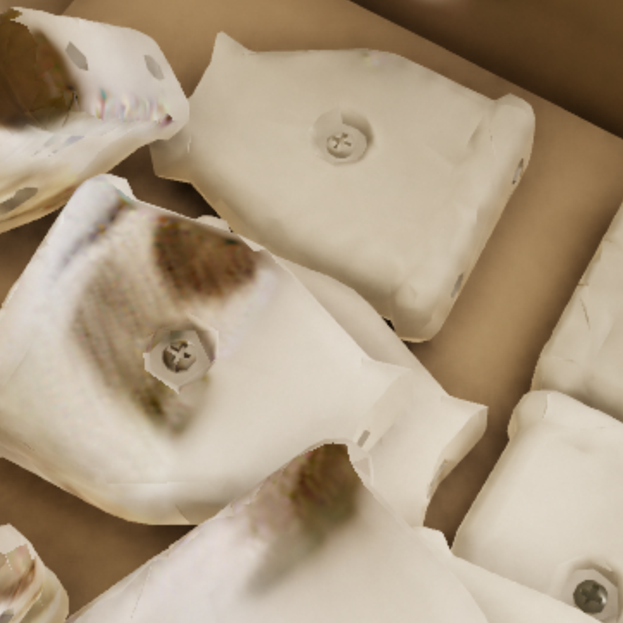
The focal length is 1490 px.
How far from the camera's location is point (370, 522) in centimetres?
14.5

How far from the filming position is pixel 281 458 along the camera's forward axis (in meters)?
0.165

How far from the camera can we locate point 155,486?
0.164 metres

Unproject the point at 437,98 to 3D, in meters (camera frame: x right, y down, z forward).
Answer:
(0.017, -0.029, 0.202)

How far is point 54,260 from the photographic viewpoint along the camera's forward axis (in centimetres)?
17.5

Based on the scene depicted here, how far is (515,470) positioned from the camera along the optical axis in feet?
0.587

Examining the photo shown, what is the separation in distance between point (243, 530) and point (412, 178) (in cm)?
6.9

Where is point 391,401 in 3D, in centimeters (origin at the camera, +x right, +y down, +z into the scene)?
(0.9, 1.0, 17.2)

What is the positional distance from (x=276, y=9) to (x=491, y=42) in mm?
34

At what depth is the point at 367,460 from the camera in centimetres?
14.9

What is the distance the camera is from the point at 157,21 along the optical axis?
228 millimetres

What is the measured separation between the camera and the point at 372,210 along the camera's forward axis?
0.639 ft

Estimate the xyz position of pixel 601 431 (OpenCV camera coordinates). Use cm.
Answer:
(3.5, 1.5, 18.0)

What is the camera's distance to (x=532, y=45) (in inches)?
8.47
